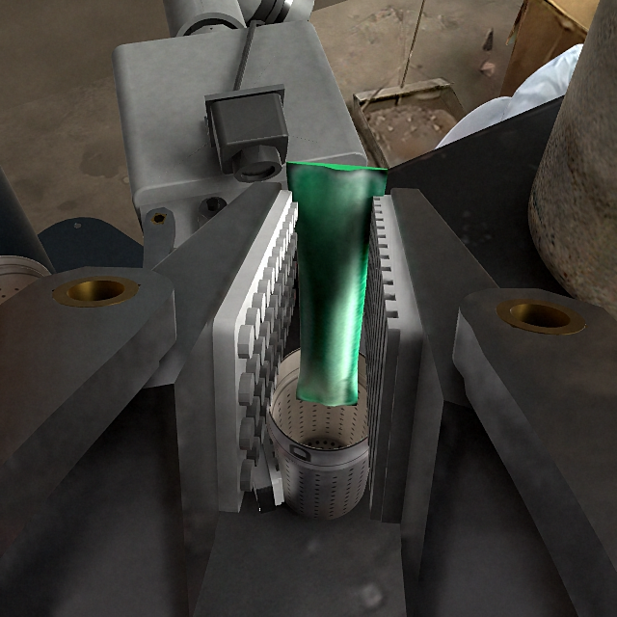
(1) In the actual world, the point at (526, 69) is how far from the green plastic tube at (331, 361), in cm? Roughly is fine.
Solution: 137 cm
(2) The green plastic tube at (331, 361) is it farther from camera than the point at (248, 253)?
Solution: Yes
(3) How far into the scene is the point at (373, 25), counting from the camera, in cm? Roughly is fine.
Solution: 184 cm
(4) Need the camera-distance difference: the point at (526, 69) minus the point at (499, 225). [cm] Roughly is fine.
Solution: 104 cm
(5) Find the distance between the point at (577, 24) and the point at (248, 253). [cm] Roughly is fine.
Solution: 131 cm
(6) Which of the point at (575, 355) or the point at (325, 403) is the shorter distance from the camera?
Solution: The point at (575, 355)
